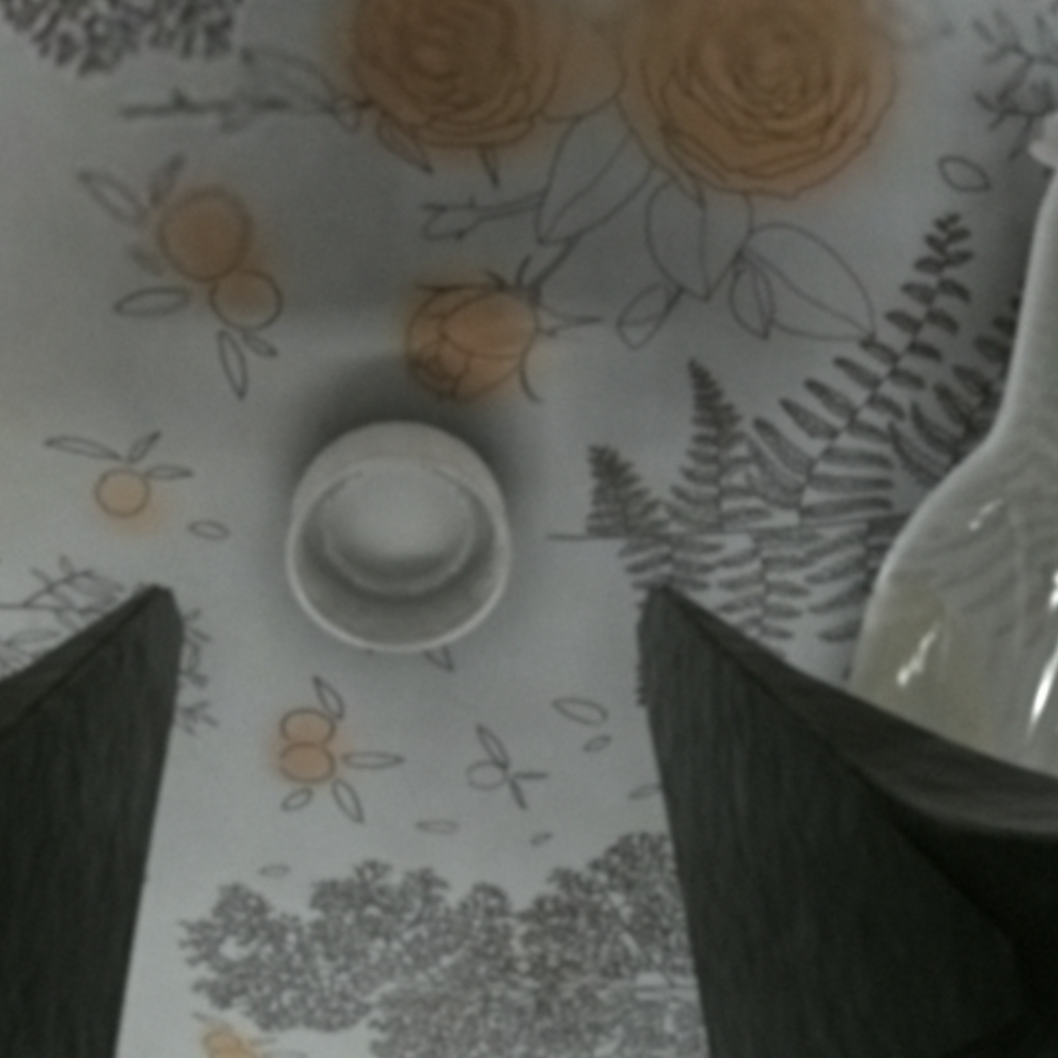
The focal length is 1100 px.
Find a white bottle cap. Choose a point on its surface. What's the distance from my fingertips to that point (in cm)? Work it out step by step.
Where the fingertips would meet: pixel (404, 572), depth ≈ 13.6 cm
White bottle cap: pixel (426, 577), depth ≈ 16.7 cm
Ahead = object depth - fingertip depth = 16.7 - 13.6 = 3.1 cm
Right of the fingertips ≈ 0.2 cm
Down from the fingertips ≈ 0.4 cm
Distance = √(ahead² + right² + down²) = √(3.1² + 0.2² + 0.4²) = 3.1 cm
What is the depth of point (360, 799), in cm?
19.0
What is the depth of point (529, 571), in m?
0.171
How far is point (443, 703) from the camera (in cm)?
18.1
